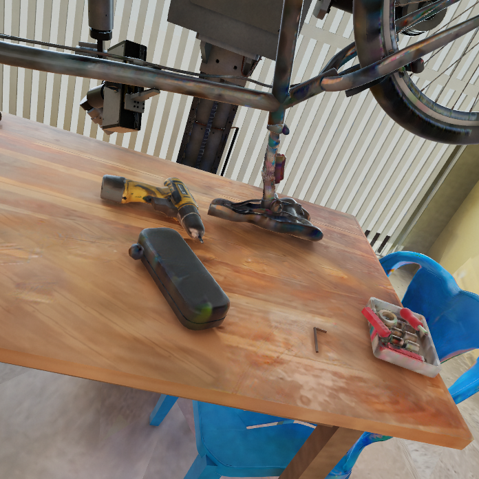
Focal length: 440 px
4.1 cm wide hole, the black case at (181, 265) pass or not
(yes/no) Answer: no
For this image, determine the depth of the red-handled screwdriver at (412, 320). Answer: about 79.3 cm
Estimate the camera's range to the yellow cordless drill at (167, 199). Answer: about 89.3 cm
